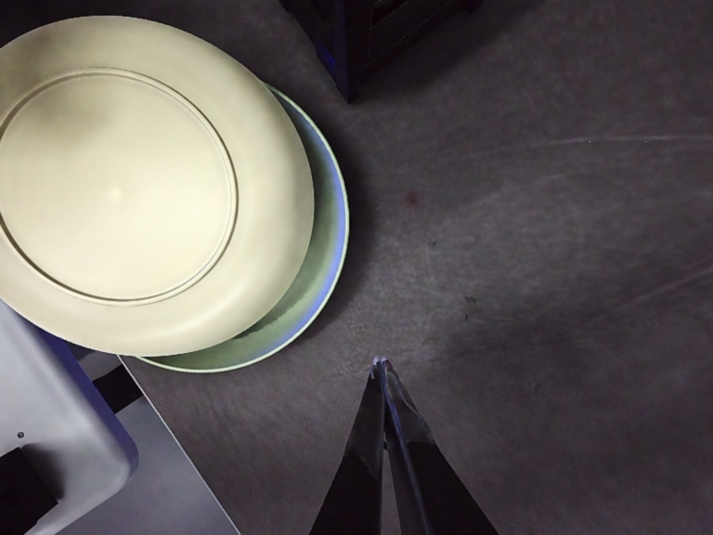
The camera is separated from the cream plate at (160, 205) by 0.134 meters.
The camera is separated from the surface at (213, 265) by 0.139 meters.
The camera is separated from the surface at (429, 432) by 0.072 meters.
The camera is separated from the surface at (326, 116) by 0.186 meters.
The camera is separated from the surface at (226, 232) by 0.137 meters.
